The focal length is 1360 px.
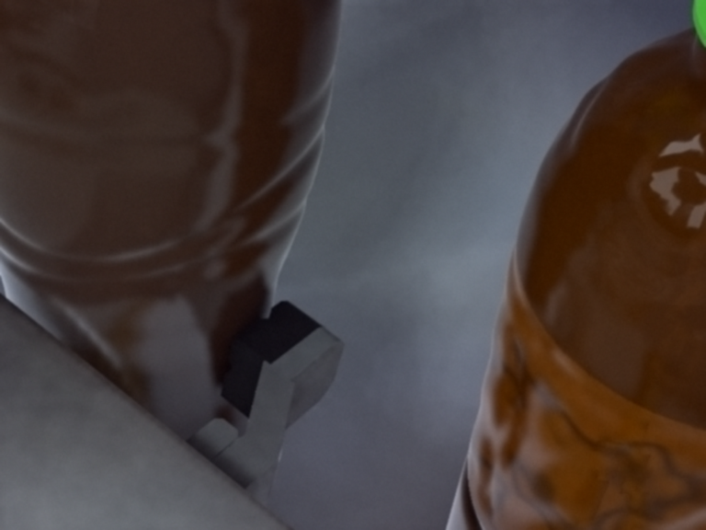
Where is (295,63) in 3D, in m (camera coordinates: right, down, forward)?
(-0.009, -0.030, 0.203)

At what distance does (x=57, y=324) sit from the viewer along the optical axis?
0.244 m

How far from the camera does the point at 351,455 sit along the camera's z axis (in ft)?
1.206

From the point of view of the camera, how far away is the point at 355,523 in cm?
35.4

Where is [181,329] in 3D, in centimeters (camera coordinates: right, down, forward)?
(-3.0, 1.2, 24.2)

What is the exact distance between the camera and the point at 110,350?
0.808ft

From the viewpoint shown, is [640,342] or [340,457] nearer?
[640,342]

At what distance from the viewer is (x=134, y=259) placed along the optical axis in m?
0.221

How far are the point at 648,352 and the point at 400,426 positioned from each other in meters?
0.192

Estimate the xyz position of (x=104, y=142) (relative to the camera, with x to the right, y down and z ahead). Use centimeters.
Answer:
(-3.6, -1.8, 19.9)

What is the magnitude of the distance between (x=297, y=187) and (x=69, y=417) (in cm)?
5.3

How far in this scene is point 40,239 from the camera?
0.221 meters

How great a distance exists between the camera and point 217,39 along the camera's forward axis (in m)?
0.191

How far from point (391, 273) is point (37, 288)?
0.616ft

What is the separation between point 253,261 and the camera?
23.4 centimetres

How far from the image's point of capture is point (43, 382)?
0.742ft

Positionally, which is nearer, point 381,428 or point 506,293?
point 506,293

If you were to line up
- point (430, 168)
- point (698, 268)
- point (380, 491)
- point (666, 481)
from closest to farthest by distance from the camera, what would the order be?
point (698, 268)
point (666, 481)
point (380, 491)
point (430, 168)

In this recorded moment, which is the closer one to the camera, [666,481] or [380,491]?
[666,481]

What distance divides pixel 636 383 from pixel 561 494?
0.035 meters

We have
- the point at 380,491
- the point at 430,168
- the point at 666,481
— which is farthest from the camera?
the point at 430,168

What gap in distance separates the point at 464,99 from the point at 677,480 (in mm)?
278

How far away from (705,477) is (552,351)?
29 mm
